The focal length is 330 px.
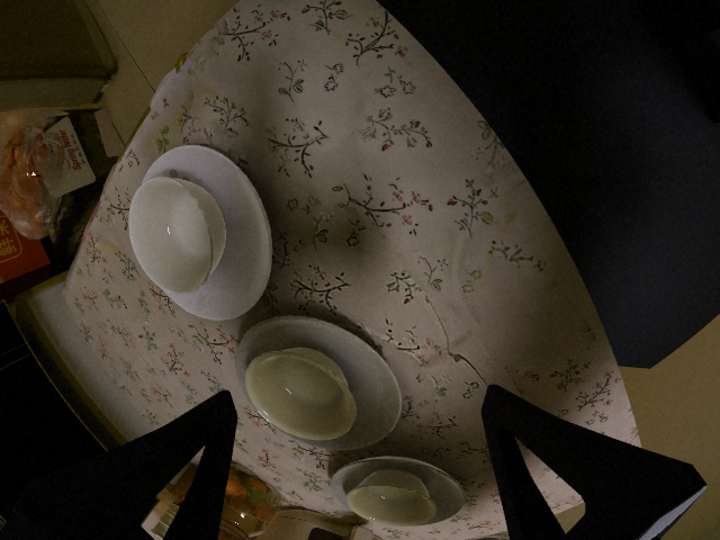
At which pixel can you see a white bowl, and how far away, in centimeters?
(197,230), 28.8 centimeters

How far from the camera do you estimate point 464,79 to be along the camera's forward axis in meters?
0.248

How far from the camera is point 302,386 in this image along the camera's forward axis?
1.069 ft

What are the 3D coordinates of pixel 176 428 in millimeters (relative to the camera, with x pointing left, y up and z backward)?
(48, -41, -70)

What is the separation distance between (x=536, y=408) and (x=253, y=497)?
1.582 feet

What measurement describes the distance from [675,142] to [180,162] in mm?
485

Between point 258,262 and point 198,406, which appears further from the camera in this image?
point 258,262

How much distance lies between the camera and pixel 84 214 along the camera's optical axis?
0.560 metres

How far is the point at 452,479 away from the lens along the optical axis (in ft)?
0.997

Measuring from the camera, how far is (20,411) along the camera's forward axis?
0.275 meters

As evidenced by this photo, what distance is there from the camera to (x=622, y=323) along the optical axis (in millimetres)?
287

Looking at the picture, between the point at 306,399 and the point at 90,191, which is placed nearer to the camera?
the point at 306,399

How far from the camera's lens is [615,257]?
0.267 meters

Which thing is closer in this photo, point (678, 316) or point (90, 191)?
point (678, 316)

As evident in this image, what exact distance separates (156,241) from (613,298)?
47.7 cm

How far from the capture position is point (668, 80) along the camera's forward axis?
185 mm

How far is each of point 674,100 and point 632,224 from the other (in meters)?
0.143

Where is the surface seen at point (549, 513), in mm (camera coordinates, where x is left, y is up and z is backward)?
(-58, -75, -70)

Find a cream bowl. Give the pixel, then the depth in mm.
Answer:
(293, 403), 327 mm
